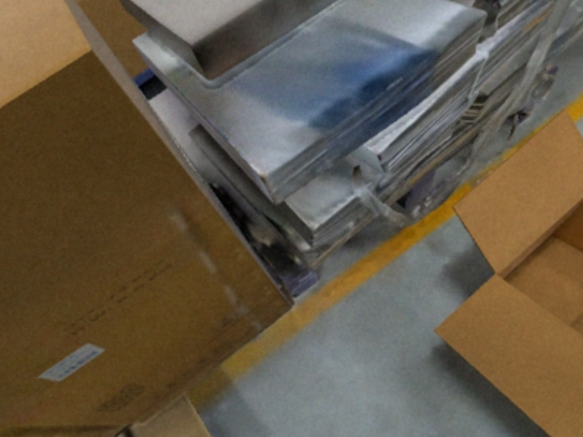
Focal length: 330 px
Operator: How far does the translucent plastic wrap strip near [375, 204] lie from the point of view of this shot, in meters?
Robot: 0.722 meters.
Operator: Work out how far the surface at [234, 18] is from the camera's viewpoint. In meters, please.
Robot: 0.581 meters.
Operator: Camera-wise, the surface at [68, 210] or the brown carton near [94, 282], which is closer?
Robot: The surface at [68, 210].
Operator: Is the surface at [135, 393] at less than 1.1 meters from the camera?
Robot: Yep.
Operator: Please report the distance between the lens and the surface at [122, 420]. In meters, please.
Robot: 0.633 meters.
